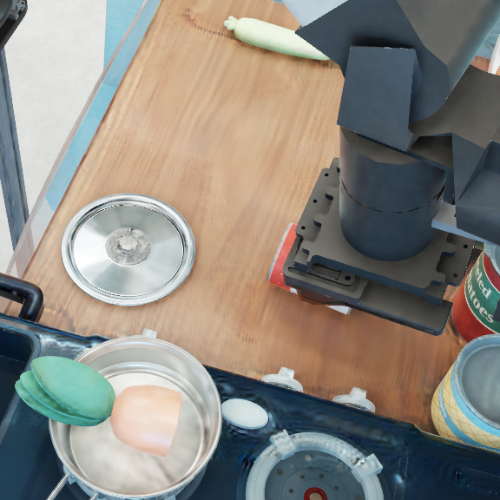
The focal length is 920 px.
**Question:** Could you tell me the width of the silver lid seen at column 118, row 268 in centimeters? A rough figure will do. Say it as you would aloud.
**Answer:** Ten centimetres.

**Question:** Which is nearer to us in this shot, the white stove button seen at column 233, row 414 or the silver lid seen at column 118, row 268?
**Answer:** The white stove button.

